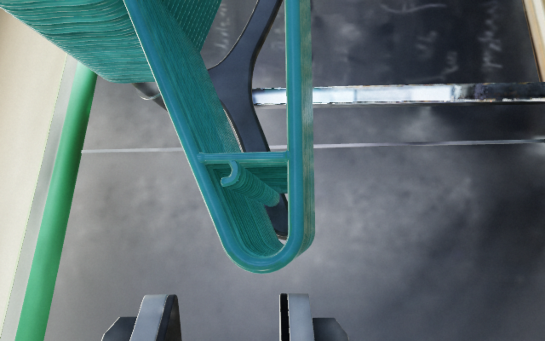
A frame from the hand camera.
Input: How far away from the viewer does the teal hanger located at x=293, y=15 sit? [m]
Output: The camera is separated from the teal hanger located at x=293, y=15 by 0.284 m.
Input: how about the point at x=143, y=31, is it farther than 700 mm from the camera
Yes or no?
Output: No
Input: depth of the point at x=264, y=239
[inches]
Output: The z-distance from the camera to the point at x=264, y=239 is 15.8 in.
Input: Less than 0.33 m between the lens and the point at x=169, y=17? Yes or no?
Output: No
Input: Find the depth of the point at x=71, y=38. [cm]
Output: The distance from the camera to the point at x=71, y=38 is 42.2 cm.
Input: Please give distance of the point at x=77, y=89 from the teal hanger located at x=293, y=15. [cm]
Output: The teal hanger located at x=293, y=15 lies at a distance from the point at x=77, y=89 of about 170.5 cm.
